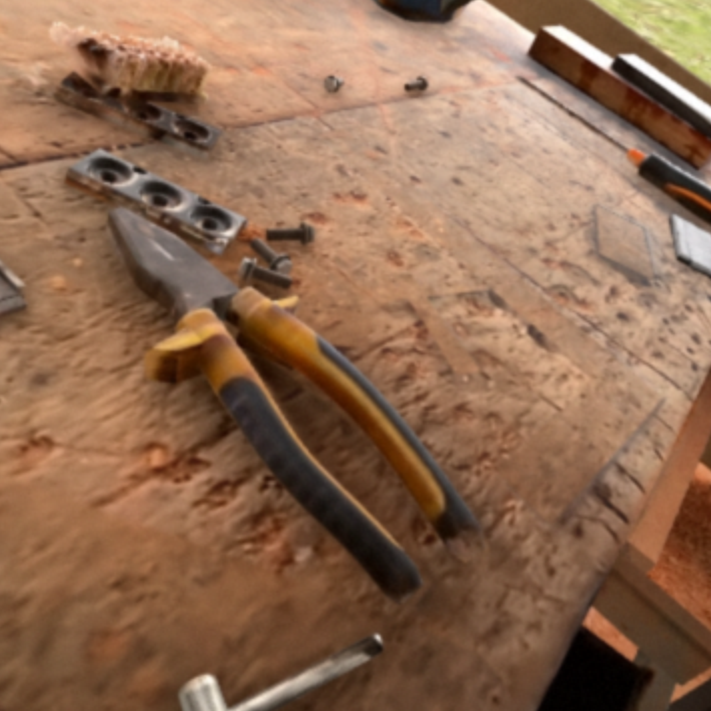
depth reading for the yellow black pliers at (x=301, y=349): 30 cm
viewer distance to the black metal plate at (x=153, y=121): 42 cm
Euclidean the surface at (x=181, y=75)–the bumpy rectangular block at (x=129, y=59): 4 cm
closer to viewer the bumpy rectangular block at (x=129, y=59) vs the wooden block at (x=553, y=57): The bumpy rectangular block
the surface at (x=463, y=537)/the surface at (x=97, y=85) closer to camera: The surface at (x=463, y=537)
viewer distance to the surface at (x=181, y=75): 43 cm
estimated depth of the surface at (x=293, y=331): 30 cm
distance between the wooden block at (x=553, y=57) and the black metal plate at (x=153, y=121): 60 cm
